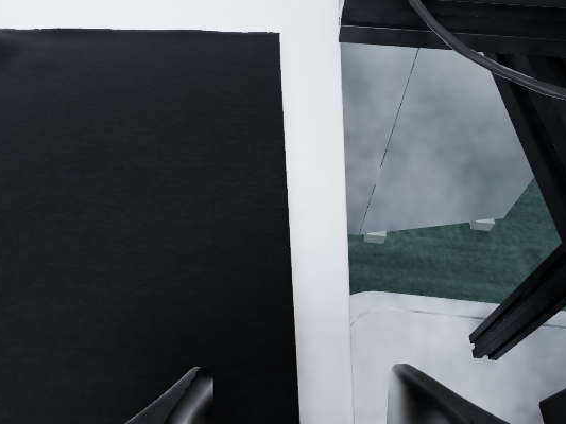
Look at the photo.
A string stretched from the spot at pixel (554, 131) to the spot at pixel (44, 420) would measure 0.24 metres.
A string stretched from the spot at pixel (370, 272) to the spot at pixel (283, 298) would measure 0.92 metres.
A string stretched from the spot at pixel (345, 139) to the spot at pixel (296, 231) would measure 0.68 metres.
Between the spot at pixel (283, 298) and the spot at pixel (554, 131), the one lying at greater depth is the spot at pixel (554, 131).
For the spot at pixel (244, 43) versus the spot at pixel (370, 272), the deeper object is the spot at pixel (370, 272).
